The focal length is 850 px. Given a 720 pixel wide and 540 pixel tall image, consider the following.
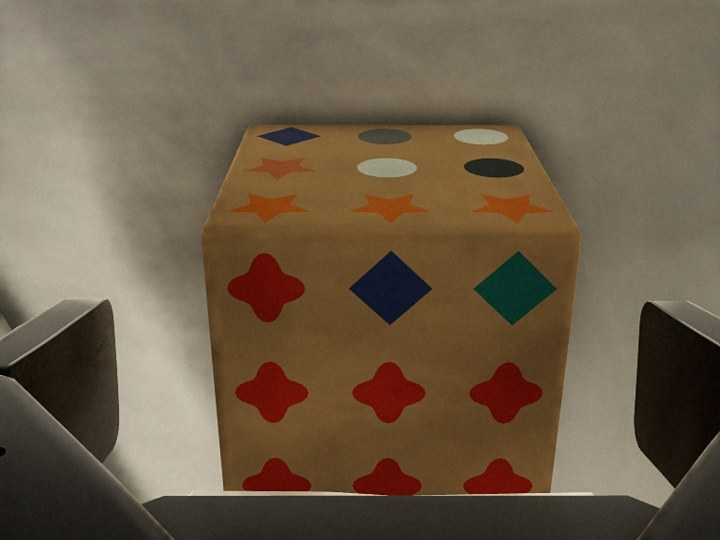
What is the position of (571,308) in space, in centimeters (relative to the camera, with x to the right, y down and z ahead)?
(3.3, 0.6, 13.3)

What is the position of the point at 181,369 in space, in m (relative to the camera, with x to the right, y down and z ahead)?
(-0.043, 0.024, 0.207)

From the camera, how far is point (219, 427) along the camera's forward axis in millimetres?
144

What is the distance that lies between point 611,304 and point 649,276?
1.1 centimetres

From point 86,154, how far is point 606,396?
0.13m

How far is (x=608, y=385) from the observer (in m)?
0.21

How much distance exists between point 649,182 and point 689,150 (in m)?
0.01

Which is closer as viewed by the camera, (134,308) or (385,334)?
(385,334)

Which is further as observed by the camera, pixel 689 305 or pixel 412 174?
pixel 412 174

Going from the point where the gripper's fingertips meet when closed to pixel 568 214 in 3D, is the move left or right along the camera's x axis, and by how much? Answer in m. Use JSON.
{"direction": "right", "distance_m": 0.031}

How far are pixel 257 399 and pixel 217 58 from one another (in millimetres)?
74

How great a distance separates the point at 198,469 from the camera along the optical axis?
0.722 feet

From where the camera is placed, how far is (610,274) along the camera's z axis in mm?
195

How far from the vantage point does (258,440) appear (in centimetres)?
14.4

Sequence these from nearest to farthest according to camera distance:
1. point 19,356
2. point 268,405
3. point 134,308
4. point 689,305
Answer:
point 19,356
point 689,305
point 268,405
point 134,308

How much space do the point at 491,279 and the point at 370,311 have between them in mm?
19

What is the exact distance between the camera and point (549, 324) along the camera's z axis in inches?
5.29

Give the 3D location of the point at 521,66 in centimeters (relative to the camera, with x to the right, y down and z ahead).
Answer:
(3.3, -4.2, 17.5)

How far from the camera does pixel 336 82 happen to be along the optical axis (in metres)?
0.18

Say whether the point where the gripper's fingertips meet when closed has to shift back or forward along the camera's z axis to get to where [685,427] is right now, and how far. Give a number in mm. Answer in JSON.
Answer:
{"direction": "back", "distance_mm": 28}

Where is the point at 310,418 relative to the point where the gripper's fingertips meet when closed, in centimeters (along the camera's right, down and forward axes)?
(-1.0, 1.2, 0.7)

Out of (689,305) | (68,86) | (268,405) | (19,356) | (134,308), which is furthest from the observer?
(134,308)

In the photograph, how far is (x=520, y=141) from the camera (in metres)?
0.17

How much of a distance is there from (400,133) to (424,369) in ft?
0.18

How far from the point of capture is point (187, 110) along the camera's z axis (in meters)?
0.18

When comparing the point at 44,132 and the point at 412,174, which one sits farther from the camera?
the point at 44,132

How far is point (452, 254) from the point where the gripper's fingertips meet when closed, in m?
0.02
